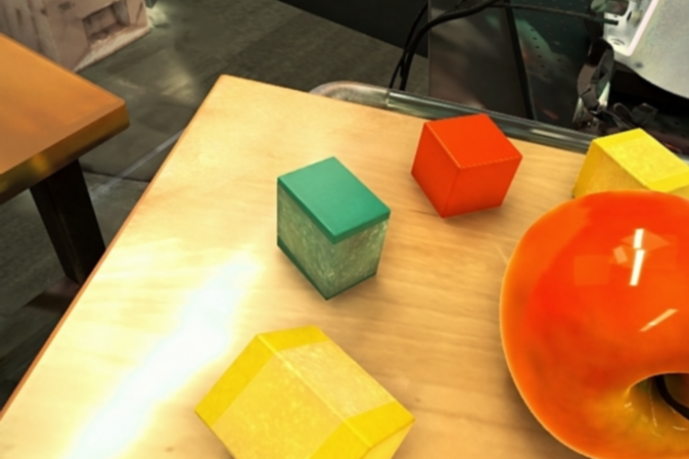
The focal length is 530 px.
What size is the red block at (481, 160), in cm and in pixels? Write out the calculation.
True span ≈ 4.9 cm
Edges: (411, 174), (520, 153)
Span in the image = √((520 - 411)² + (174 - 153)²) = 111 px
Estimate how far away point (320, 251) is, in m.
0.175
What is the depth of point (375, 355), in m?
0.179
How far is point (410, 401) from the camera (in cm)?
17.0
